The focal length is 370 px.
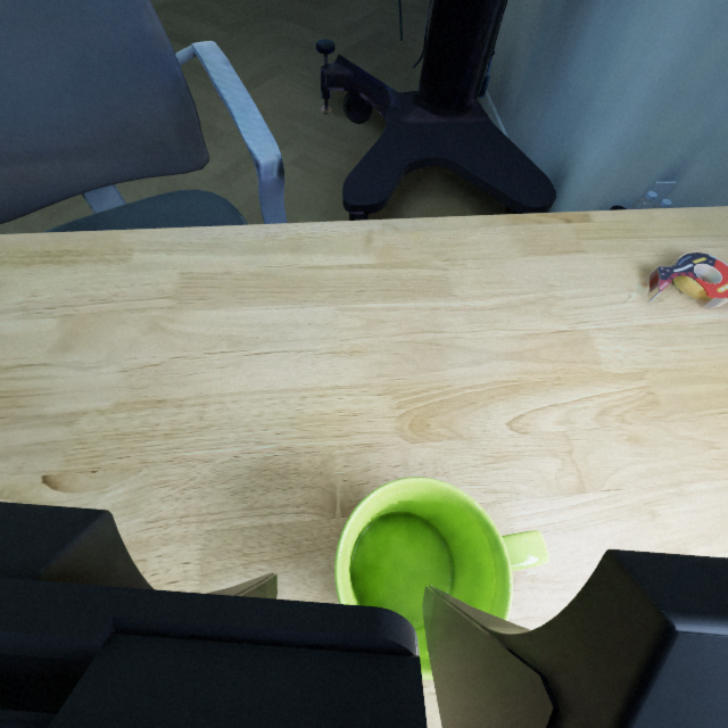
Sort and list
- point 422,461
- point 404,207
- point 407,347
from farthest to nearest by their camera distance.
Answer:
point 404,207 > point 407,347 > point 422,461

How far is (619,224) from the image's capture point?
44.7 centimetres

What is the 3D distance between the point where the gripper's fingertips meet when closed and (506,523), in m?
0.18

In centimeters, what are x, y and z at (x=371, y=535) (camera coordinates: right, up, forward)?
(0.5, -12.2, 26.4)

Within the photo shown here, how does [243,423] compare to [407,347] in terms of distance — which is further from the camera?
[407,347]

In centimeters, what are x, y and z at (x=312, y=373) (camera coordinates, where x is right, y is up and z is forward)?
(-4.7, -0.9, 33.4)

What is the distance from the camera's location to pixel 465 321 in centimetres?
36.8

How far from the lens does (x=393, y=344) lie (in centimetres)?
35.2

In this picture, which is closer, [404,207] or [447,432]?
[447,432]

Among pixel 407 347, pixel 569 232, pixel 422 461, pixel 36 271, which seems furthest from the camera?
pixel 569 232

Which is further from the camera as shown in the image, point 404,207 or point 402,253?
point 404,207

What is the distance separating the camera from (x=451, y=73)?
1425 millimetres

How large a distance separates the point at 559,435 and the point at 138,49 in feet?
2.81

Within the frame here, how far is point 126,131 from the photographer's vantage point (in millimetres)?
696

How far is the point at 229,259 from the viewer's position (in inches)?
15.68

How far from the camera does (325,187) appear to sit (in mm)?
1552

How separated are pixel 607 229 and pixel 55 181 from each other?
0.94 m

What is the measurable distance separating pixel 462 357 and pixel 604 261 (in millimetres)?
220

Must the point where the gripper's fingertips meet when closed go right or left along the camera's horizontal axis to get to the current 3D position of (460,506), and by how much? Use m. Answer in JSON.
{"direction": "right", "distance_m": 0.057}

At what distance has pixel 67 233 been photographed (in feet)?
1.34

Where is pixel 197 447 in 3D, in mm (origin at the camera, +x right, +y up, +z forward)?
(-135, -68, 298)

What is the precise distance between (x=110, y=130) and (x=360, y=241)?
0.61 m

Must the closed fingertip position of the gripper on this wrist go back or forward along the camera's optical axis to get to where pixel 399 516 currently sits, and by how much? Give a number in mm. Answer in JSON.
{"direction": "forward", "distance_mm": 127}

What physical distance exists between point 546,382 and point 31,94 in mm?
894

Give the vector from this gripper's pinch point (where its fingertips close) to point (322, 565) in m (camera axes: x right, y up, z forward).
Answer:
(-0.024, -0.055, 0.117)

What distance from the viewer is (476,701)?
0.09 m

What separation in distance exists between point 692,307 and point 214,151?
1.84m
